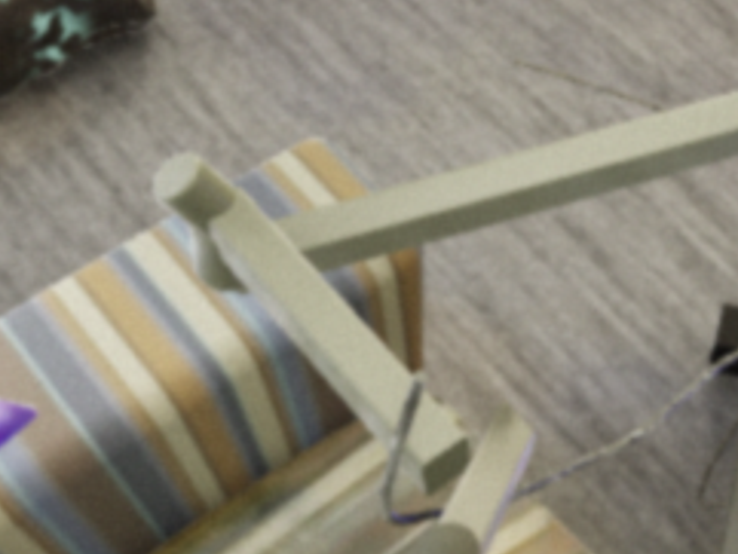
Using depth, how far is point 316,549 from point 399,206? Tell me briefly.
24.6 inches or so.

Using depth, how far is point 271,102 from point 32,393? Tell me briefly.
40.6 inches or so.

Using depth, how far is point 252,206 from point 166,527? Tell me briefly.
26.3 inches or so.

Quick one: point 271,102 nearer the lens than point 249,485? (Y/N)
N.

In terms of distance from the camera, does point 252,206 exceed point 316,549? (Y/N)
N.

point 399,206 further than 27 inches from cam
(Y/N)
N.

What's the depth of point 32,393 in this frame? Tell me briefly.
That's 37.0 inches.

